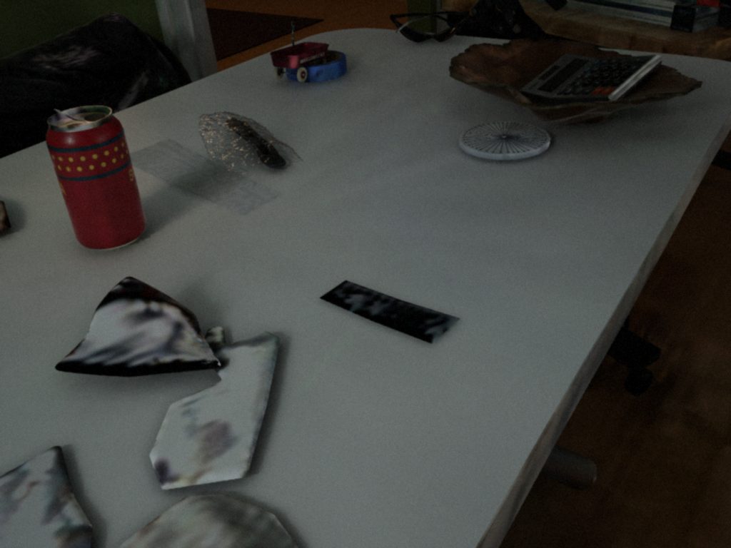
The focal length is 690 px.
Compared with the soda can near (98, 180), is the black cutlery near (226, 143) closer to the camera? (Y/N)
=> N
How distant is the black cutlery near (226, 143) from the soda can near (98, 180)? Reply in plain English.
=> ~239 mm
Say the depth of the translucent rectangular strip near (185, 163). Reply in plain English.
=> It's about 810 mm away.
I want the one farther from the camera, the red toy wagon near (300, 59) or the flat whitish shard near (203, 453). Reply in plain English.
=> The farther one is the red toy wagon.
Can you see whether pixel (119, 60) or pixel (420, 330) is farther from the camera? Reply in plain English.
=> Pixel (119, 60) sits farther back.
